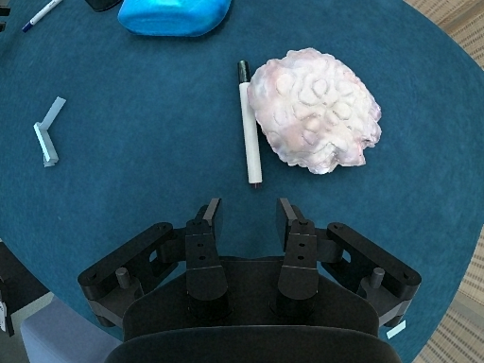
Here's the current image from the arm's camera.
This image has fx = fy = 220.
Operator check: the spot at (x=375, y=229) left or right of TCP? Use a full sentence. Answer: In the photo, the spot at (x=375, y=229) is found to the right of the gripper.
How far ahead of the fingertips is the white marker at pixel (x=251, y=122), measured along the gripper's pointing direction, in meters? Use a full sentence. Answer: Projected onto the approach axis, the distance from the fingertips to the white marker at pixel (x=251, y=122) comes to 0.091 meters.
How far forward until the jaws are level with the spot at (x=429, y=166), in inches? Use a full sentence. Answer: The along-axis distance from the fingertips to the spot at (x=429, y=166) works out to 3.6 inches.
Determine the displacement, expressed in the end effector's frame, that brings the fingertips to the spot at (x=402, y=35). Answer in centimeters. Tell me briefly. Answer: Move 23.7 centimeters right, 21.7 centimeters up and 14.3 centimeters forward.
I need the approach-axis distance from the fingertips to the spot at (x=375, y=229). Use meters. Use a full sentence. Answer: The gripper's remaining advance to be level with the spot at (x=375, y=229) is 0.073 meters.
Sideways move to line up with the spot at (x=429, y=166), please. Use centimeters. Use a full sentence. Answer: Compared with the fingertips, the spot at (x=429, y=166) sits off to the side by 25.3 centimeters right.
